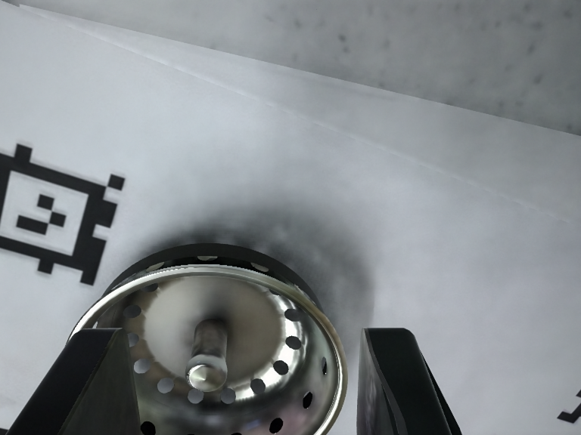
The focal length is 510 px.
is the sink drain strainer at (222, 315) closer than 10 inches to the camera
yes
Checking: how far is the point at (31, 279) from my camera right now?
6.4 inches
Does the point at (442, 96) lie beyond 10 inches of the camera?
no
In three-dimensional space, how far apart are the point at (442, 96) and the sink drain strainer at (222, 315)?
3.8 inches
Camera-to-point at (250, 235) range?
6.4 inches
